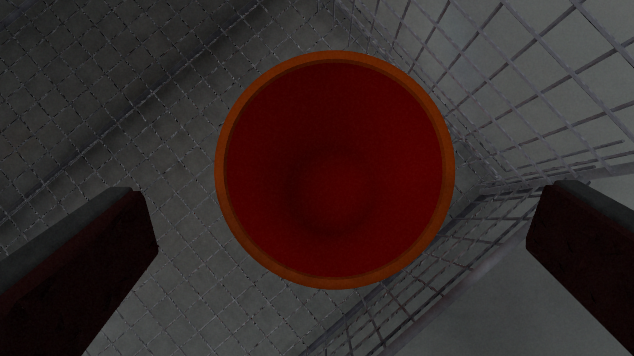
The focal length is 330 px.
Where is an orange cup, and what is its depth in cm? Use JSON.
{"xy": [314, 128], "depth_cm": 15.1}
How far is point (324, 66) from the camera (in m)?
0.101
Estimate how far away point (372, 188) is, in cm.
17.3
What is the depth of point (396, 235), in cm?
11.7
